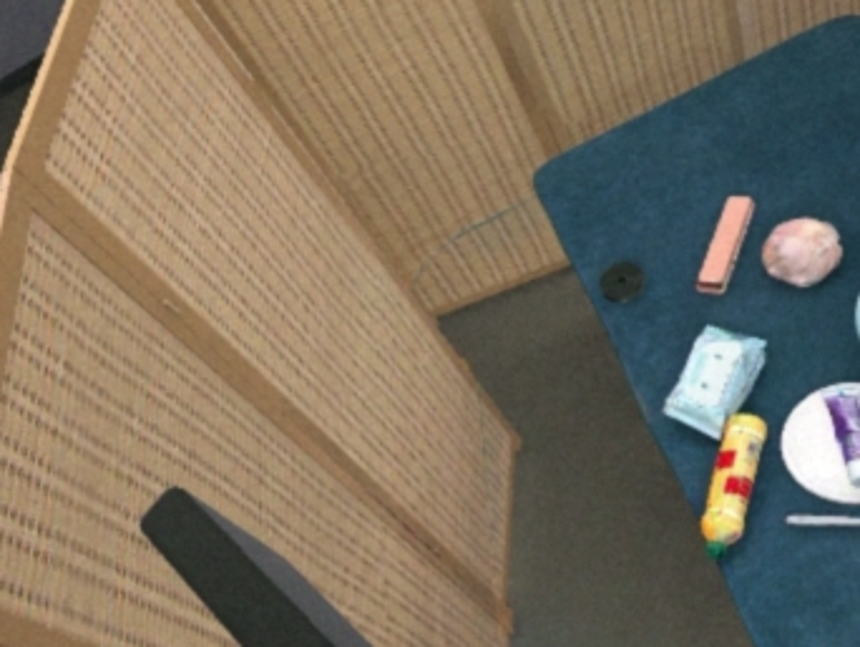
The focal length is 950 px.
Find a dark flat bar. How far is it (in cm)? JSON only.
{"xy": [275, 638], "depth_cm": 54.8}
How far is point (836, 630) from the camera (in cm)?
135.4
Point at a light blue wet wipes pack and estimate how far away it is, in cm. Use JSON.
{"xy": [707, 409], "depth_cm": 152.3}
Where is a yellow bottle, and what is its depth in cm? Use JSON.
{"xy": [733, 477], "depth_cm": 145.8}
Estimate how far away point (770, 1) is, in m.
2.332
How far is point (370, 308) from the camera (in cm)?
181.8
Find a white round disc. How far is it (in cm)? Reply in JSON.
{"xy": [815, 434], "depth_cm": 148.1}
